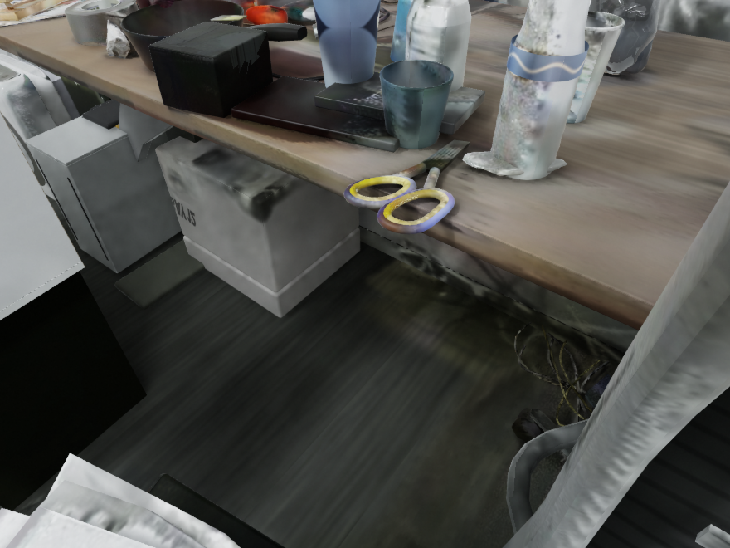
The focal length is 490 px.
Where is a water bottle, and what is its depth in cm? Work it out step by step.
Position in the image: (554, 63)
Opposite edges: (510, 45), (583, 66)
Span in pixels = √((583 - 510)² + (66 - 45)²) = 76 px
Physical span ≈ 6.3 cm
Distance = focal length · physical span / span in pixels = 490 · 6.3 / 76 = 40.6 cm
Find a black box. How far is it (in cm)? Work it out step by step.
Position in the image: (240, 55)
Opposite edges: (158, 83), (270, 55)
Span in pixels = √((270 - 158)² + (83 - 55)²) = 115 px
Physical span ≈ 14.3 cm
Distance = focal length · physical span / span in pixels = 490 · 14.3 / 115 = 60.9 cm
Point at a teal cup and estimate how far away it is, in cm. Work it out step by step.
Position in the image: (420, 100)
Opposite edges: (416, 59), (416, 149)
Span in pixels = 149 - 59 = 90 px
Physical span ≈ 9.7 cm
Distance = focal length · physical span / span in pixels = 490 · 9.7 / 90 = 52.8 cm
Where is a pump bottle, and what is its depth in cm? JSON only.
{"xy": [449, 7], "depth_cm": 52.0}
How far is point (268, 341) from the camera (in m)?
1.316
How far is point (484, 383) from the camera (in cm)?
120.0
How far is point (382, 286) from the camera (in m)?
1.455
